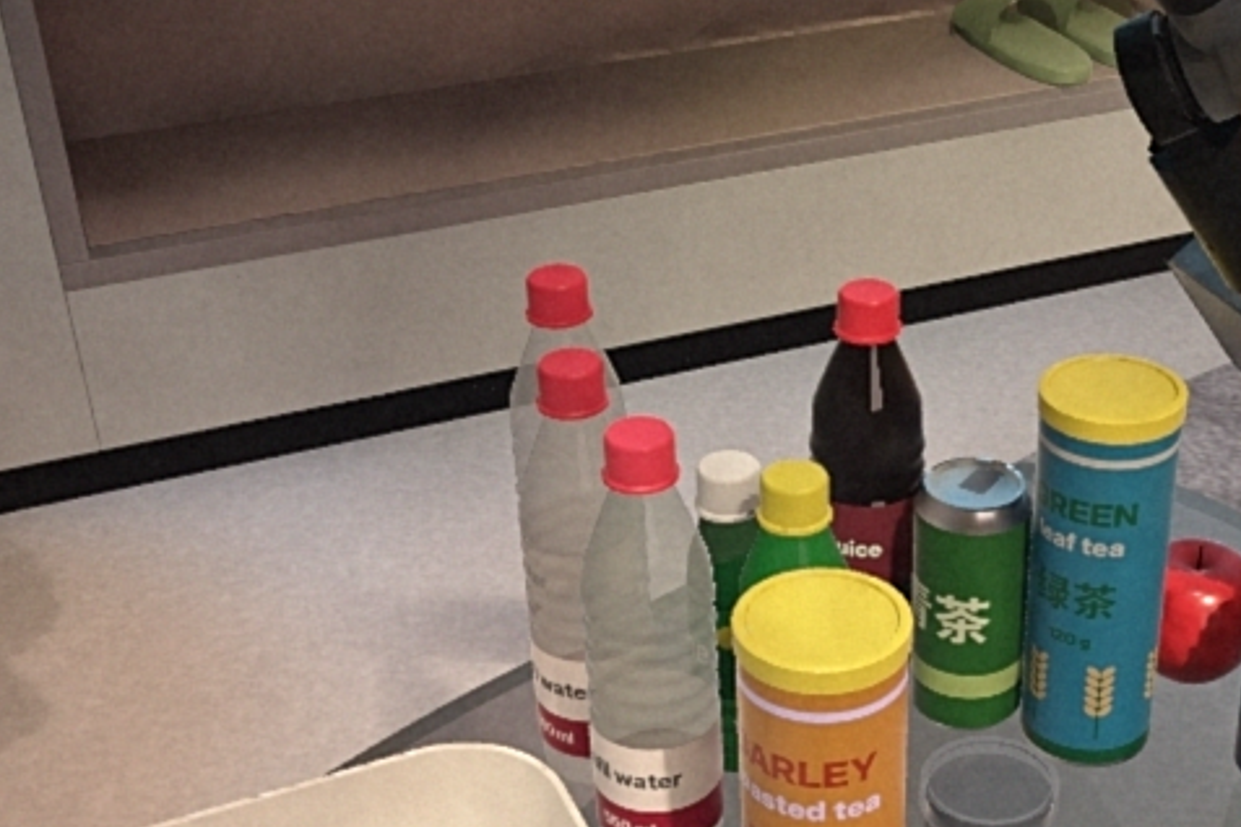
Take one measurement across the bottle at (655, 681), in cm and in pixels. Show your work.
True size ≈ 5.7 cm
Endpoints: (587, 685), (717, 679)
Apparent size = sqrt((717 - 587)^2 + (685 - 679)^2) = 130 px
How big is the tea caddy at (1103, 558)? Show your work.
True size ≈ 20.7 cm
Endpoints: (1092, 766), (1115, 354)
Apparent size = sqrt((1115 - 1092)^2 + (766 - 354)^2) = 413 px
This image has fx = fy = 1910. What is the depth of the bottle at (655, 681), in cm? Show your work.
Depth = focal length * true size / apparent size = 1910 * 5.7 / 130 = 83.7 cm
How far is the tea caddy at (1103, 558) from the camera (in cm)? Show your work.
Depth = focal length * true size / apparent size = 1910 * 20.7 / 413 = 95.7 cm
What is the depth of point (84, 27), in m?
2.02
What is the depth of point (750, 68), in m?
2.25
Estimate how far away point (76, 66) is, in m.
2.03
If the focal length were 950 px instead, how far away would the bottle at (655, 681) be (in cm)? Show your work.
Depth = focal length * true size / apparent size = 950 * 5.7 / 130 = 41.7 cm
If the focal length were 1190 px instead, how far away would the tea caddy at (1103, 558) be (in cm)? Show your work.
Depth = focal length * true size / apparent size = 1190 * 20.7 / 413 = 59.6 cm
